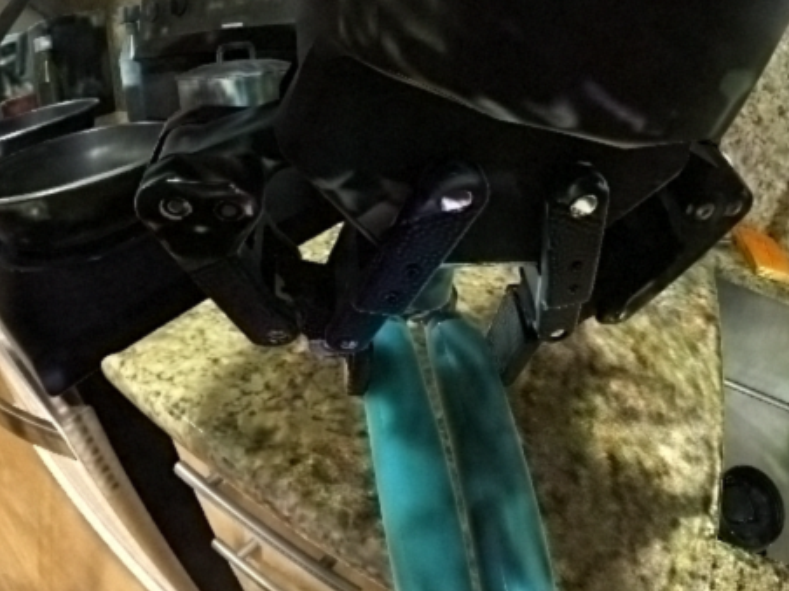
remaining end effector advance to the point at (240, 356) (meters): 0.119
remaining end effector advance to the point at (283, 443) (meters): 0.091
the point at (283, 443) side-to-side offset from the gripper axis (meters): 0.064 left
side offset from the jaws to the point at (240, 356) (meters): 0.101 left
